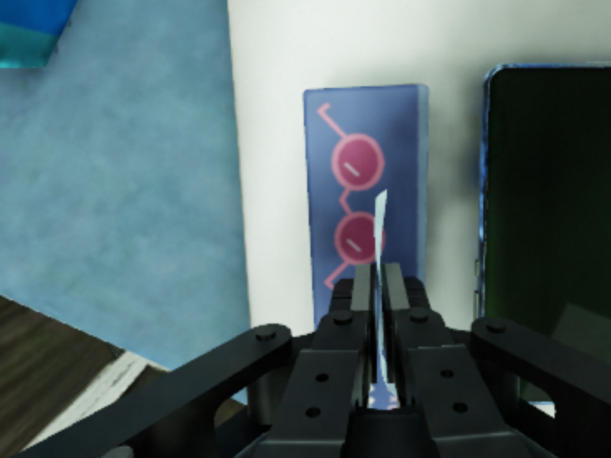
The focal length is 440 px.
Comparing the spot at [483, 194] with the spot at [92, 198], the nearer to the camera is the spot at [483, 194].
Comparing the spot at [236, 170] with the spot at [37, 349], the nearer to the camera is the spot at [236, 170].
Comparing the spot at [140, 399] with the spot at [228, 244], the nearer to the camera is the spot at [140, 399].
The segment joining the spot at [483, 194] and the spot at [140, 399] has a length of 0.150 m.
